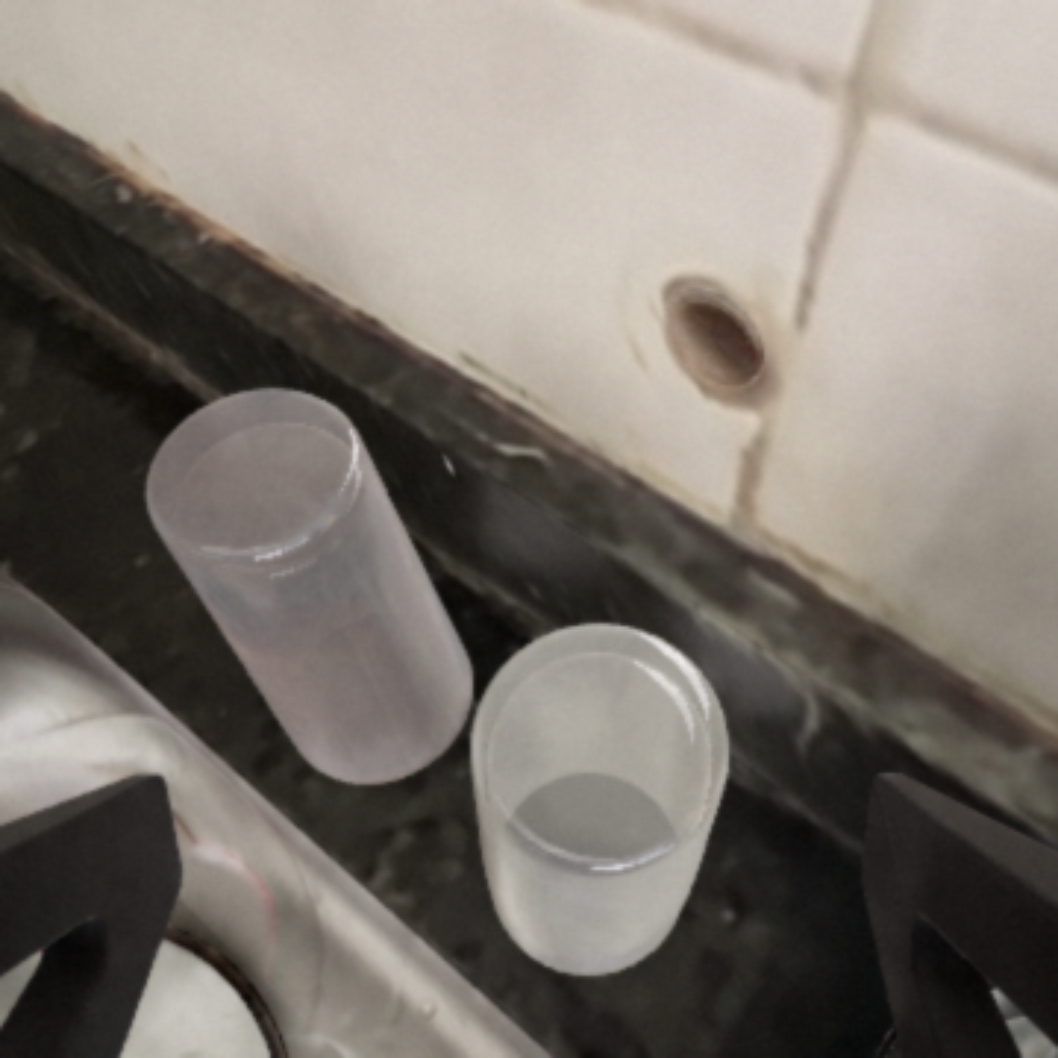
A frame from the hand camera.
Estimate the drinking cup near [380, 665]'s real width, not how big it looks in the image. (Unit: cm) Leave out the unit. 5.1
